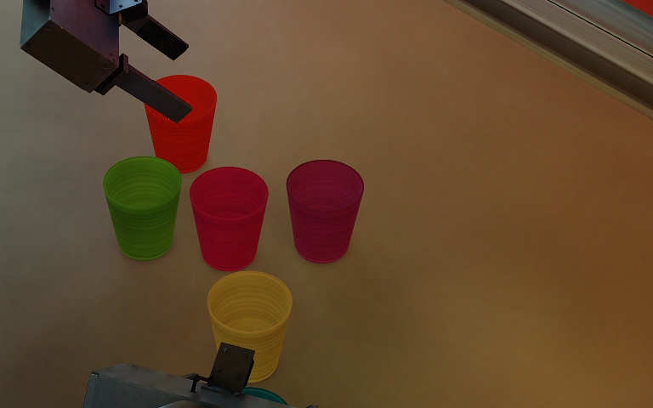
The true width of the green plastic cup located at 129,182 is 0.2ft.
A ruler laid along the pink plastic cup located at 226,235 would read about 0.3ft.
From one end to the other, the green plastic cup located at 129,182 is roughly 0.3ft.
